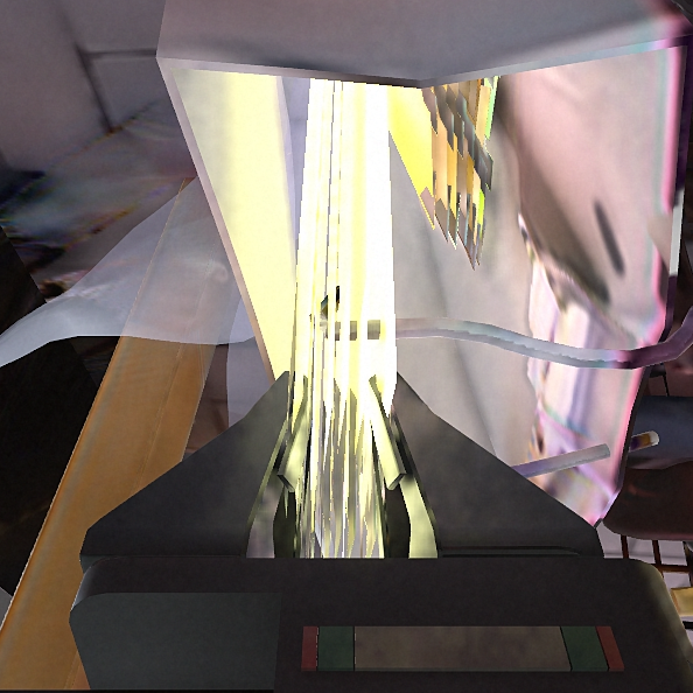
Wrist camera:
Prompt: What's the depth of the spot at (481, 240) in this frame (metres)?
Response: 0.299 metres

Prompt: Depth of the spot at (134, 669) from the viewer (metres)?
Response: 0.093 metres

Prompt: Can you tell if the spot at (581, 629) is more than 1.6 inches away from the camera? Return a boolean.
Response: True

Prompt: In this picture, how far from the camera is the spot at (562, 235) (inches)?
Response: 8.2 inches

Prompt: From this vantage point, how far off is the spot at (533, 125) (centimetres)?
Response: 21.5 centimetres

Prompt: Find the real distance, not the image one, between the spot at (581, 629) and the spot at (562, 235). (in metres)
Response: 0.148 metres

